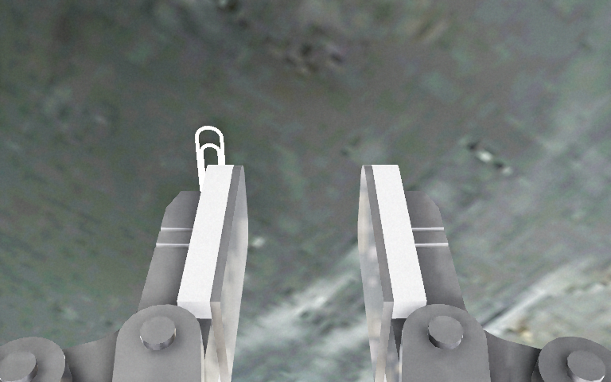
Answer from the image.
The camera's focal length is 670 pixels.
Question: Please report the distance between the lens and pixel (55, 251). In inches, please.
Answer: 8.4 in

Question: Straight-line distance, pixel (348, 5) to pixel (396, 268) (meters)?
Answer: 0.077 m

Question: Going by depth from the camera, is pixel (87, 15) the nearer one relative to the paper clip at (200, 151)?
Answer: yep

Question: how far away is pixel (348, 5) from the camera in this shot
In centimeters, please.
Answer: 16.0 cm

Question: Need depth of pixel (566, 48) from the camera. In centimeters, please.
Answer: 16.7 cm

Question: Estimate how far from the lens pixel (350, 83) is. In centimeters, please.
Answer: 17.3 cm

